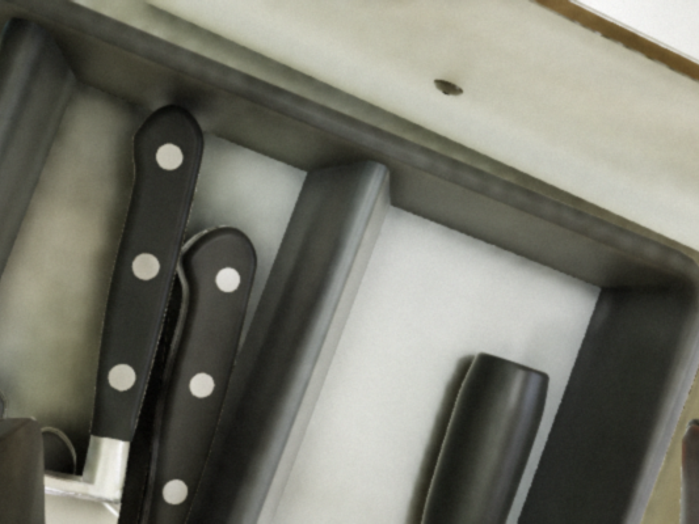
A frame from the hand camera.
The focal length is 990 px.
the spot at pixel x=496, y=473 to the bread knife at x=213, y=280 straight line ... 10.8 cm
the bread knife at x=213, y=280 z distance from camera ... 30.3 cm
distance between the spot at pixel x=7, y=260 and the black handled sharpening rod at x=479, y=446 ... 16.0 cm
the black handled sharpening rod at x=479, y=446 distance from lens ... 31.3 cm
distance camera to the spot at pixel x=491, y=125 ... 30.0 cm
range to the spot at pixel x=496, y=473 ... 31.2 cm
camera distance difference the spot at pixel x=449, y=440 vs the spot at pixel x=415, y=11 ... 9.7 cm
